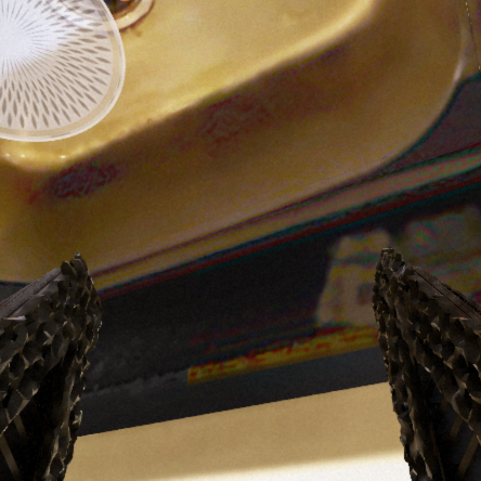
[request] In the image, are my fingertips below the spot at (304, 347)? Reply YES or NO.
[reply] NO
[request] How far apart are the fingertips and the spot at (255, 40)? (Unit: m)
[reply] 0.449
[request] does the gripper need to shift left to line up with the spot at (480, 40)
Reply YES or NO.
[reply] NO
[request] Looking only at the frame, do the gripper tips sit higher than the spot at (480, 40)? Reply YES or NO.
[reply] NO
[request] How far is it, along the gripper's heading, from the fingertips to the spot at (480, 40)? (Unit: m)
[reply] 0.244
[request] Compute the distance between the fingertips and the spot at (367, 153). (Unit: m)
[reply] 0.345
